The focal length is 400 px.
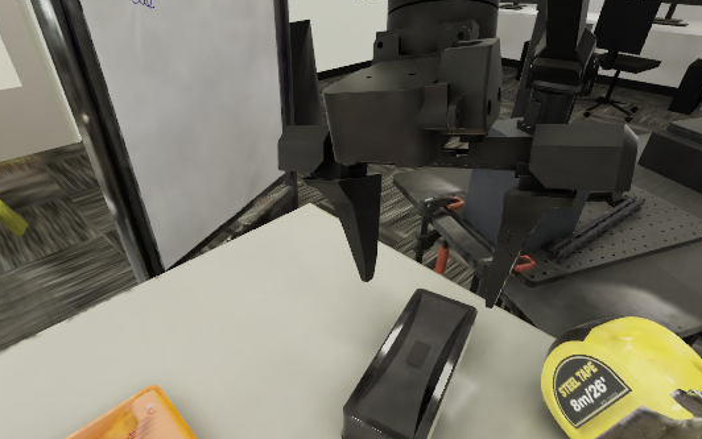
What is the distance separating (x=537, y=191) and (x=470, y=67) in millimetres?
80

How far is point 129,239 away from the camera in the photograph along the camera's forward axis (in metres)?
0.791

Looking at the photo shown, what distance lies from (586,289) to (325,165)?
60.3 cm

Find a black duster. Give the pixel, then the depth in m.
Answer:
[387,390], 0.236 m

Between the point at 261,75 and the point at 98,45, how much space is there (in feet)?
1.574

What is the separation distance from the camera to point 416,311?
292 mm

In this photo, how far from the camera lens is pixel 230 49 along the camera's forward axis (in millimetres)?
954

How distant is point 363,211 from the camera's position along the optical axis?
0.261 m

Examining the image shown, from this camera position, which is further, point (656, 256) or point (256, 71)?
point (256, 71)

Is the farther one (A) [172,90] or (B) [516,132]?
(A) [172,90]

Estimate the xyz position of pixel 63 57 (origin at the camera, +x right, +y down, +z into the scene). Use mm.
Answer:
(-429, -241, 604)

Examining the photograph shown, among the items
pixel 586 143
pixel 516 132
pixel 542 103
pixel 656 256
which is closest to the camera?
pixel 586 143

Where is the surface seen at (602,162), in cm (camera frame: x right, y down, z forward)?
(10.3, -2.3, 17.0)

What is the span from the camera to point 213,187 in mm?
1004

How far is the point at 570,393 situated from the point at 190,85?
873 mm

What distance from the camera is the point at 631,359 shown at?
20.1cm

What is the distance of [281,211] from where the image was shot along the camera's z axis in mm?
1354

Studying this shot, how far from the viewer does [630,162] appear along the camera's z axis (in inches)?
6.63
